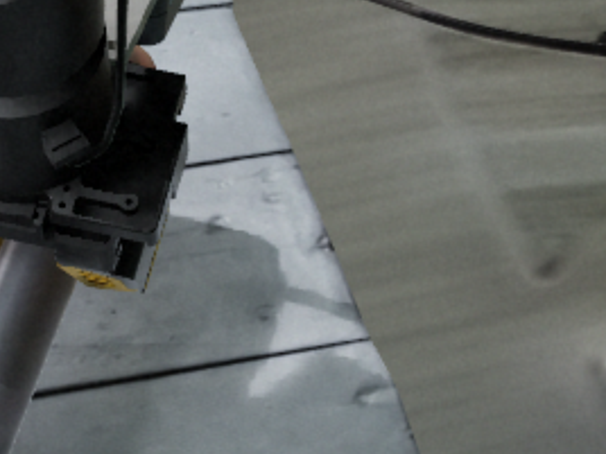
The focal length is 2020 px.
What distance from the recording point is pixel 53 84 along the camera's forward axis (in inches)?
22.96

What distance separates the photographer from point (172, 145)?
2.114ft

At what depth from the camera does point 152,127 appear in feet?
2.12

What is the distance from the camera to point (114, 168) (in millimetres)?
640

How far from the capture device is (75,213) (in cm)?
63.2

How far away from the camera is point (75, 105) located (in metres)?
0.60
